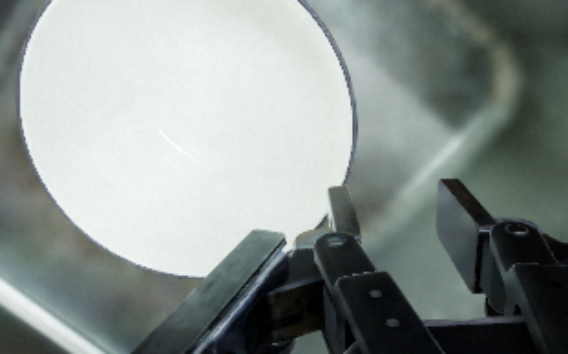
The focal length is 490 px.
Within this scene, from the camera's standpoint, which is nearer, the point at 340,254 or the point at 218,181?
the point at 340,254

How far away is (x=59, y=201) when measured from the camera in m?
0.23

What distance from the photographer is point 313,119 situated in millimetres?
260

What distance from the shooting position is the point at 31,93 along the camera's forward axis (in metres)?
0.22

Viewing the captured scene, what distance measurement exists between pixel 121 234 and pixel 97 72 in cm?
8.6

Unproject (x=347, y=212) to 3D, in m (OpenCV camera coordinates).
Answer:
(0.019, 0.010, 0.145)

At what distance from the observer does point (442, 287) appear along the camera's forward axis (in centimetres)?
24.0

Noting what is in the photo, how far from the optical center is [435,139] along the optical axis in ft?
1.01

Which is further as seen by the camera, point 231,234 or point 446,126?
point 446,126

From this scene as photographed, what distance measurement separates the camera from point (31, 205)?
349mm

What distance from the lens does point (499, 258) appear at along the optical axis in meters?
0.12

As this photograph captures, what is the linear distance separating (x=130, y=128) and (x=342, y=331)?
210 millimetres

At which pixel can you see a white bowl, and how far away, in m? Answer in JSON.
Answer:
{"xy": [121, 132], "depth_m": 0.275}

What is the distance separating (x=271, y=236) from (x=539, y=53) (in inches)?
7.62

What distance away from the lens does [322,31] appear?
19.4 cm

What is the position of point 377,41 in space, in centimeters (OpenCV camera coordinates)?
(5.6, -8.2, 29.1)

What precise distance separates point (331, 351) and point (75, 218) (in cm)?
16.5

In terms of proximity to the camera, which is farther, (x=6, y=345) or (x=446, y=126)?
(x=6, y=345)
